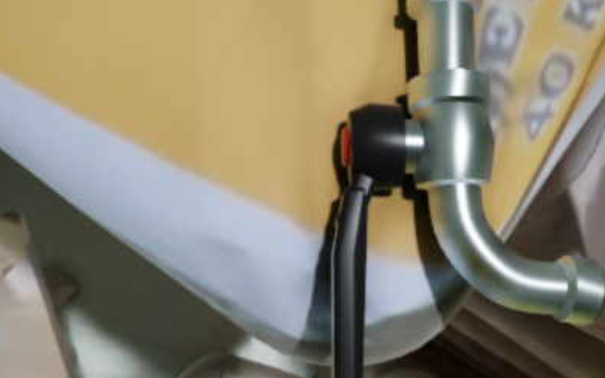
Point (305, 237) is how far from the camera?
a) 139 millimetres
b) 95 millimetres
a) 139 millimetres
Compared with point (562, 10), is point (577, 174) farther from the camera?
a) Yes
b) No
a) Yes
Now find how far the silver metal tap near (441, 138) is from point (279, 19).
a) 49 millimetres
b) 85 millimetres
a) 49 millimetres
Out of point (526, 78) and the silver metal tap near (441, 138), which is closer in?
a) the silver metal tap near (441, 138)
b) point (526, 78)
a) the silver metal tap near (441, 138)
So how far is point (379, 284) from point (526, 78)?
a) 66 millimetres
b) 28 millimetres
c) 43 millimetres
a) 66 millimetres
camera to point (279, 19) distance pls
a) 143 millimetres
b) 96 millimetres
a) 143 millimetres
